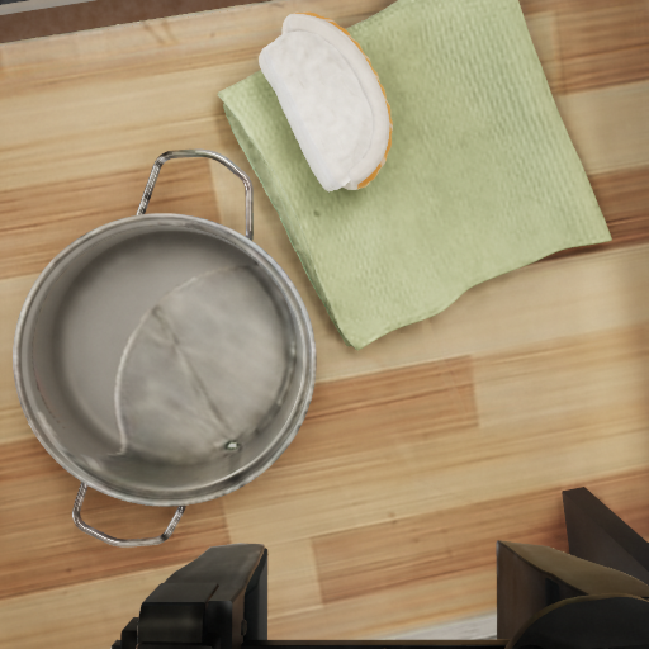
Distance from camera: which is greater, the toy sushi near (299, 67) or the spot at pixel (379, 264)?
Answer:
the spot at pixel (379, 264)
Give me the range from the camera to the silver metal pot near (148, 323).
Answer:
24.3 centimeters
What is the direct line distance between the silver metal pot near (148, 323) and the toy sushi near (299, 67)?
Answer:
10.4 centimeters
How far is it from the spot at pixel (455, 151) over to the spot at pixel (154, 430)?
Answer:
15.1 centimeters
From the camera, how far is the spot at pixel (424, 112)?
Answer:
23.6 centimeters
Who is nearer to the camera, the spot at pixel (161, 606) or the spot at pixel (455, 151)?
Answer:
the spot at pixel (161, 606)
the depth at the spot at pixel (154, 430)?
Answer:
24.9 centimeters
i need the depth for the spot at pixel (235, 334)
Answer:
24.7 centimeters
